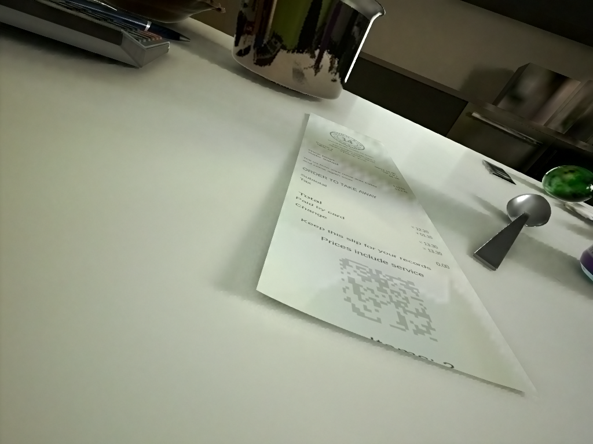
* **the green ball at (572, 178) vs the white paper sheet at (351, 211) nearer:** The white paper sheet.
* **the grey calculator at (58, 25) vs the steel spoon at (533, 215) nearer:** The grey calculator.
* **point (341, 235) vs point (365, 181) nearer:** Point (341, 235).
